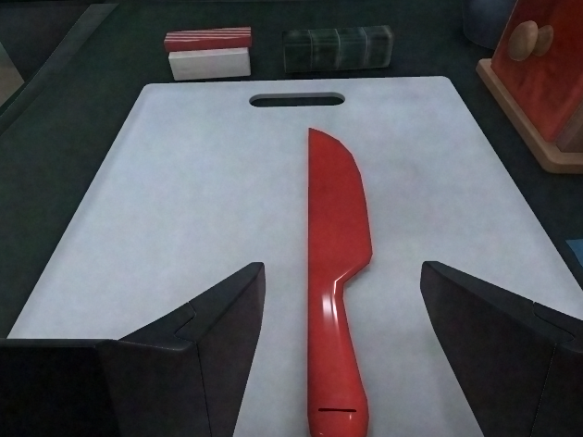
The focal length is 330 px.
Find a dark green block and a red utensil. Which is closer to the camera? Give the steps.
Dark green block: pixel (378, 43), depth ≈ 30.4 cm
Red utensil: pixel (344, 193), depth ≈ 20.5 cm
Depths: 20.5 < 30.4
Closer to the camera: red utensil
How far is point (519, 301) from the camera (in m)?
0.07
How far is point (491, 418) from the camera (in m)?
0.07
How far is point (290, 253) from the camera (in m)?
0.18
